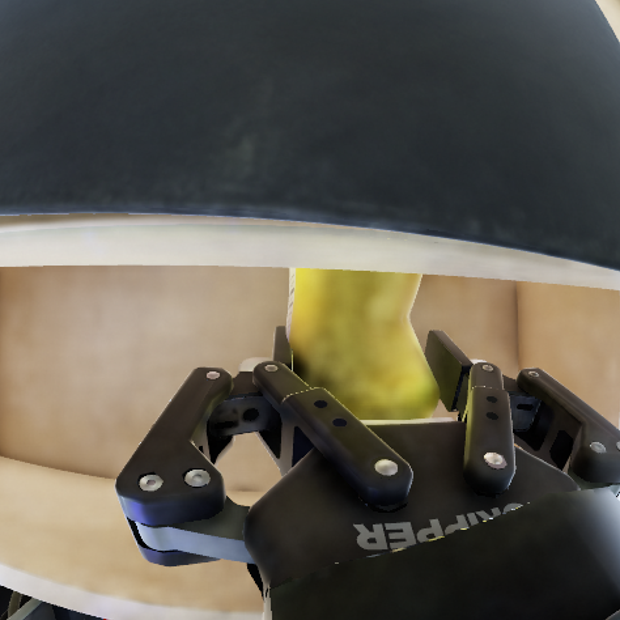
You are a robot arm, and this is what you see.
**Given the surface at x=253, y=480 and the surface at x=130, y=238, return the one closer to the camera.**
surface at x=130, y=238

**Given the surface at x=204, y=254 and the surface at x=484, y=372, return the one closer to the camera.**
surface at x=204, y=254

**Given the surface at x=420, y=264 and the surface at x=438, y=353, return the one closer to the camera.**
surface at x=420, y=264

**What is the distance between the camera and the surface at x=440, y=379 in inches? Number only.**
5.9

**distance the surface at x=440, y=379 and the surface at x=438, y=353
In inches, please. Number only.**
0.4

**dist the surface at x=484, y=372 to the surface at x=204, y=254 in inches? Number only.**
4.1

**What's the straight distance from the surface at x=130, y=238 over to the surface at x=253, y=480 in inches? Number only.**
7.0

